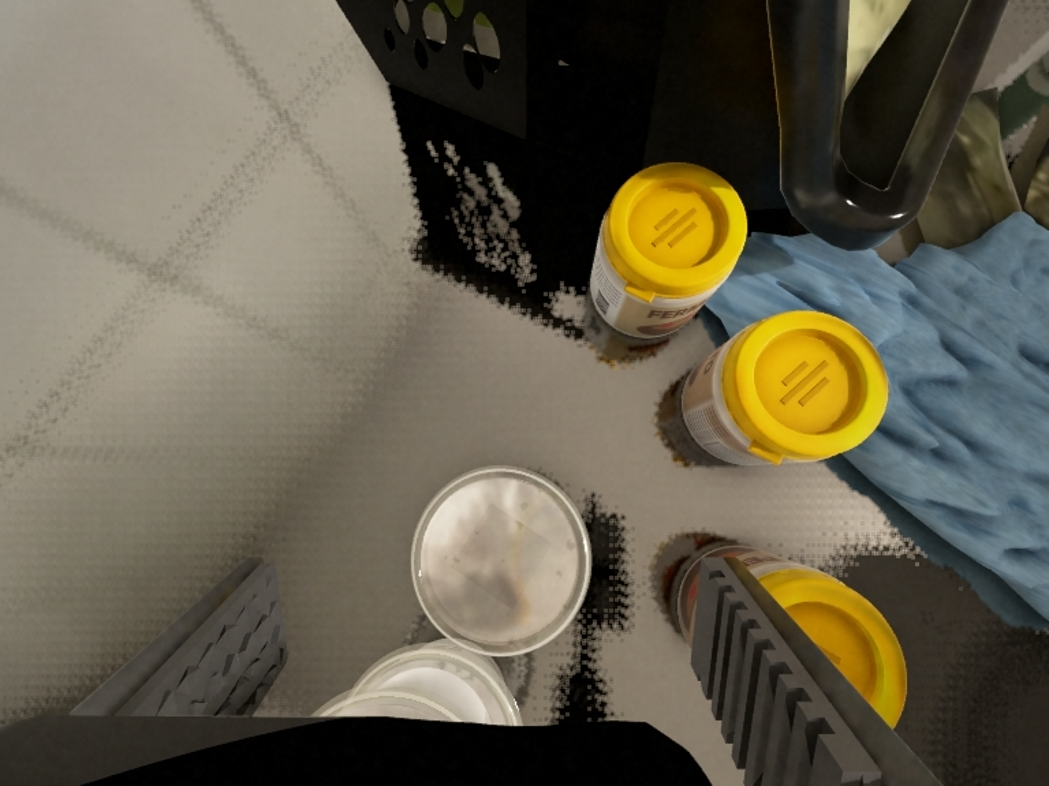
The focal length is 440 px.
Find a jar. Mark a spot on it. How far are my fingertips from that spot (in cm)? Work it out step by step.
Where the fingertips would meet: at (493, 611), depth ≈ 8.6 cm
Jar: at (704, 392), depth ≈ 18.3 cm
Ahead = object depth - fingertip depth = 18.3 - 8.6 = 9.7 cm
Right of the fingertips ≈ 8.1 cm
Down from the fingertips ≈ -4.3 cm
Total distance = √(ahead² + right² + down²) = √(9.7² + 8.1² + (-4.3)²) = 13.3 cm
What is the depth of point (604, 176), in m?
0.24
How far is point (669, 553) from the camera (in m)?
0.21
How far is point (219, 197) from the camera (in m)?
0.26
